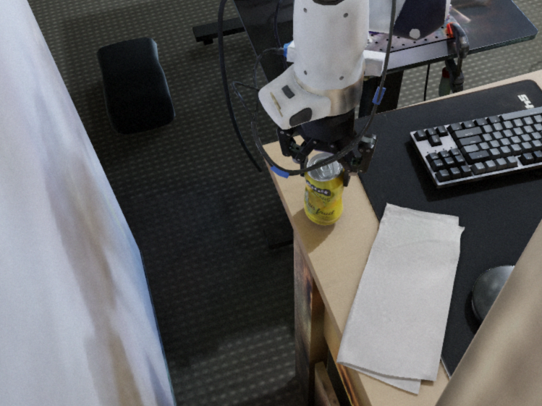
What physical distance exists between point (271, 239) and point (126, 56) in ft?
3.01

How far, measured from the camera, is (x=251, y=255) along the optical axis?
1875 mm

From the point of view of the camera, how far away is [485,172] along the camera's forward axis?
1018 millimetres

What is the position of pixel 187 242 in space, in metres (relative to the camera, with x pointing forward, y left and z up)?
(1.912, 0.265, -0.123)

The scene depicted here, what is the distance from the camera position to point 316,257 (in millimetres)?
965

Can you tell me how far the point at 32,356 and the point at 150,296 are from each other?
48.03 inches

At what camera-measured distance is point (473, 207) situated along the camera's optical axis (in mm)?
1004

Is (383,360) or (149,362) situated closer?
(383,360)

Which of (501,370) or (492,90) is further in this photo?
(492,90)

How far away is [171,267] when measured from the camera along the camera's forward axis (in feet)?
6.11

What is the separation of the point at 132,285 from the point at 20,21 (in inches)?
26.91

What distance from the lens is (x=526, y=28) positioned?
4.293 ft

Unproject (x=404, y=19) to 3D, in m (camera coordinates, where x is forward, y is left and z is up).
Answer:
(0.709, -0.156, 0.216)

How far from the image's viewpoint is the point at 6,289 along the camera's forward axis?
56.2cm

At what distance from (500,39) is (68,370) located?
3.553 ft

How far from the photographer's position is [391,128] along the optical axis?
1.12m

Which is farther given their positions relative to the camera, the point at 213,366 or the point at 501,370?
the point at 213,366
